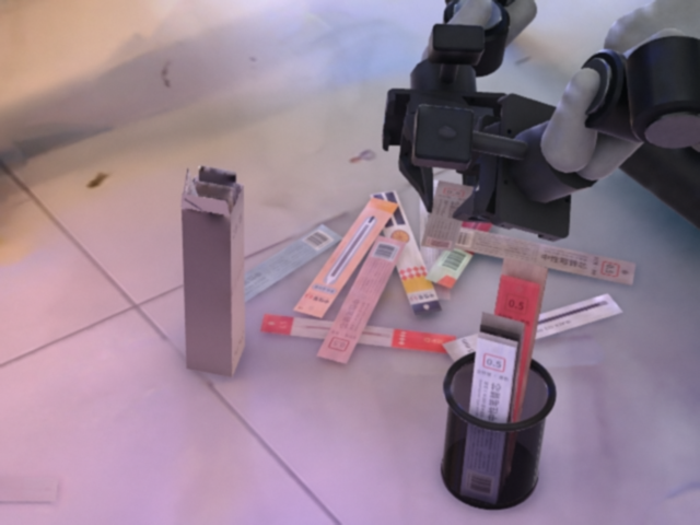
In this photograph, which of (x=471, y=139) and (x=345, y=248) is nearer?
(x=471, y=139)

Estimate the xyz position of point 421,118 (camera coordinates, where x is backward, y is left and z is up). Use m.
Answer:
(-1.530, -0.052, 0.105)

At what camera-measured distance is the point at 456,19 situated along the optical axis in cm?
179.6

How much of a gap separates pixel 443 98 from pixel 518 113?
0.170 meters

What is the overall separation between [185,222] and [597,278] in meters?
0.428

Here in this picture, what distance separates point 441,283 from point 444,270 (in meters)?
0.017

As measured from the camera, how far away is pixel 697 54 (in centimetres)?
143.7

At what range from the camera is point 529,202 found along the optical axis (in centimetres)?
157.1

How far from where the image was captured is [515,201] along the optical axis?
156.4 cm

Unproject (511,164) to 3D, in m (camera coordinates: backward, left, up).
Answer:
(-1.564, -0.120, 0.073)

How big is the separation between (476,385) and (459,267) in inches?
12.03

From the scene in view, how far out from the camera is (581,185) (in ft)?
5.059

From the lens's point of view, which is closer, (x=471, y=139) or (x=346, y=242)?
(x=471, y=139)

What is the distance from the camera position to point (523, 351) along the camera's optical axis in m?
1.692

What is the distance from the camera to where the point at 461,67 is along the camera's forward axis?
1.776 metres

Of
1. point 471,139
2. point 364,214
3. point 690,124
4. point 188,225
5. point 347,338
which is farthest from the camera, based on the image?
point 364,214

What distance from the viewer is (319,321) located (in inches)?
74.40
